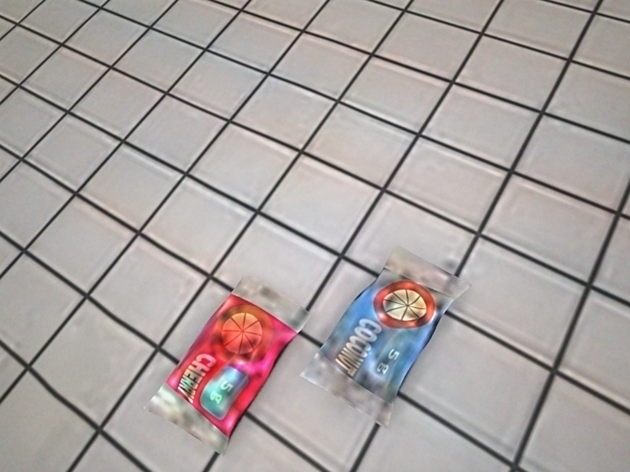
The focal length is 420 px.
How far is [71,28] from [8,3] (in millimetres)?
68

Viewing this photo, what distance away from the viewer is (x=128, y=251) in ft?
0.669

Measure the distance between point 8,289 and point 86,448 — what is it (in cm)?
9.0

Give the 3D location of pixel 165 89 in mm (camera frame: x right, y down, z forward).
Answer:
(-88, -87, 246)

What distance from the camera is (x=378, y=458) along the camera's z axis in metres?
0.155

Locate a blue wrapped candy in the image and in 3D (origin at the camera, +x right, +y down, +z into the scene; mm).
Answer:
[370,343], at (22, 43, 164)

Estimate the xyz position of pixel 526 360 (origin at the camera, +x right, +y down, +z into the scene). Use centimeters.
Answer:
(8.2, 4.8, 16.2)

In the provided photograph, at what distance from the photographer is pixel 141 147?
0.755ft

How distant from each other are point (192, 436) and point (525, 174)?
18.5cm

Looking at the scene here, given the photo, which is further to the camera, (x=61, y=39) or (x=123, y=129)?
(x=61, y=39)

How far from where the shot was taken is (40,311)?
0.646ft

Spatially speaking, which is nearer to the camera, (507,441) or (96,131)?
(507,441)

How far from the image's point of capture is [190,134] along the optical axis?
0.229 meters

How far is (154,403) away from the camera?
17.2 centimetres

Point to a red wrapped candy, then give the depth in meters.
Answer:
(258,324), 0.174 meters

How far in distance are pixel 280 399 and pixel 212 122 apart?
0.491ft

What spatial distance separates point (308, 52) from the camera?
0.795 feet

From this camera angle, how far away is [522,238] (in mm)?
182

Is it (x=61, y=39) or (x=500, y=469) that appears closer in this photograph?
(x=500, y=469)
